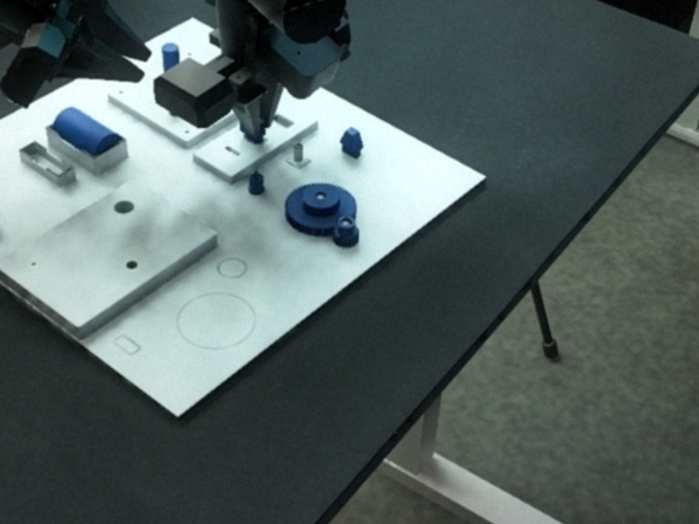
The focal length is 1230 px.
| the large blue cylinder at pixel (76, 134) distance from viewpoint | 1.10 m |
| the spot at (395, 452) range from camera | 1.91 m |
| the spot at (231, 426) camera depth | 0.90 m |
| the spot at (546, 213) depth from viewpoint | 1.09 m |
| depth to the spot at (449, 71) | 1.25 m |
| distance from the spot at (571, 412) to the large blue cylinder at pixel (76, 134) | 1.19 m |
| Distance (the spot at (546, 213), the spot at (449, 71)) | 0.23 m |
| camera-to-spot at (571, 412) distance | 2.05 m |
